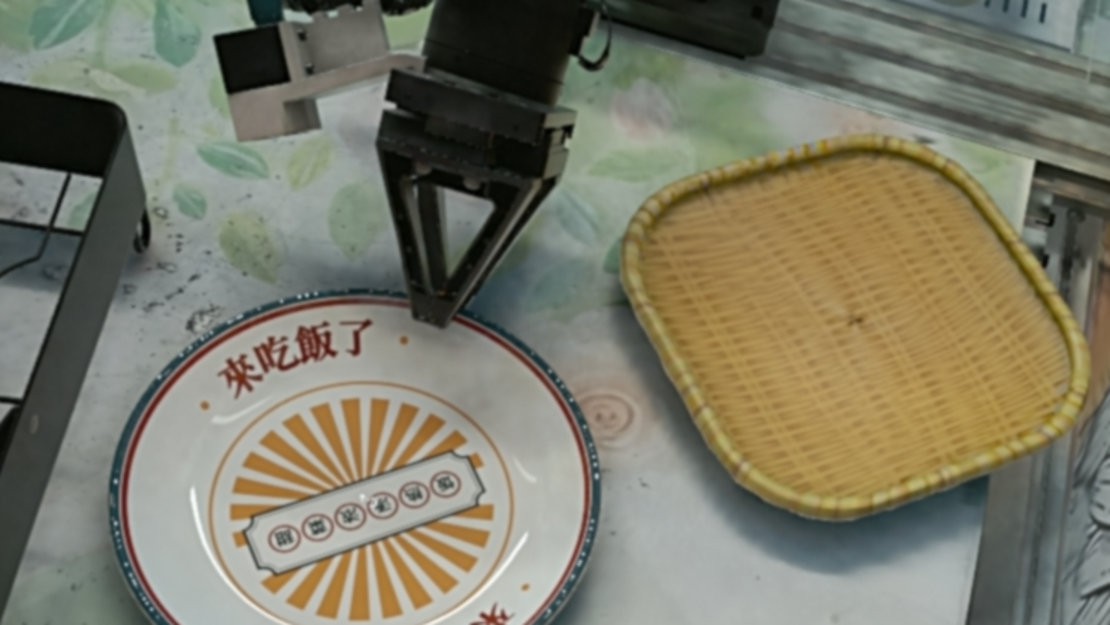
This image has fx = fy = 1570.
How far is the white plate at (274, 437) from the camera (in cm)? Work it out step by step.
True size ≈ 19.9 cm
Opposite edges: (107, 497), (601, 497)
Apparent size = 601 − 107 = 494 px
Distance = focal length × true size / apparent size = 1570 × 19.9 / 494 = 63.2 cm
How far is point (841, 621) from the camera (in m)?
0.684
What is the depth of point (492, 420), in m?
0.695
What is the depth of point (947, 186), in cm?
79.8
